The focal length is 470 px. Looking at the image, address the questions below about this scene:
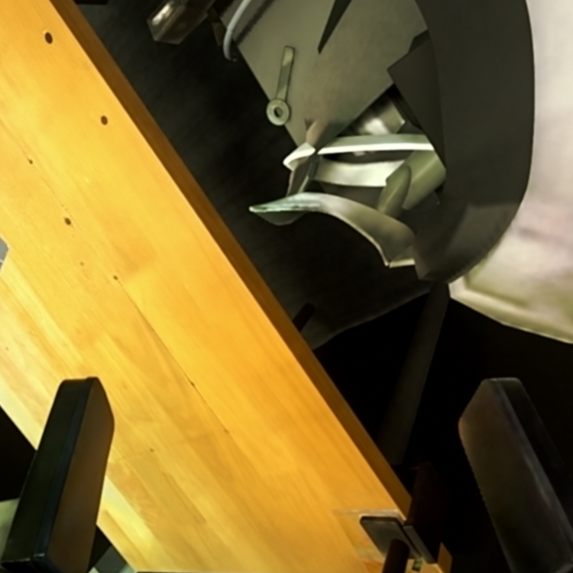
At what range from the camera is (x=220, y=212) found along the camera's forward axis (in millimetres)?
1447

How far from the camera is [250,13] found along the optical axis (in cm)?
33.4

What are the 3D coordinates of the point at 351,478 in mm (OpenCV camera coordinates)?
(64, 195, 481)

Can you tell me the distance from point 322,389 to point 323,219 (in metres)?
0.918

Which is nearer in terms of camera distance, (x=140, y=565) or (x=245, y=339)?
(x=245, y=339)

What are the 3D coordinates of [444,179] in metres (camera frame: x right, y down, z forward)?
(0.098, -0.067, 0.304)

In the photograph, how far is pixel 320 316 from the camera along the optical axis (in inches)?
58.03

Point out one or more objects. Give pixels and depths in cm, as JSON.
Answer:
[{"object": "spanner", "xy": [286, 66], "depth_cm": 33.9}]

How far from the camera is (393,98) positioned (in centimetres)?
32.4

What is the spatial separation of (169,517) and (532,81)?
0.712 metres

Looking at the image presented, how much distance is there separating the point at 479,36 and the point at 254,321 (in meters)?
0.321

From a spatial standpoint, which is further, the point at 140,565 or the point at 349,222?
the point at 140,565

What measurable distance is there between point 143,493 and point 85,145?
1.673ft

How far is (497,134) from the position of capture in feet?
0.509

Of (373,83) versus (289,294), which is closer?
(373,83)

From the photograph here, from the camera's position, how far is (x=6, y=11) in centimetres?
39.3

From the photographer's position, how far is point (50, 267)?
52.9 centimetres

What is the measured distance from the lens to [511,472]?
97mm
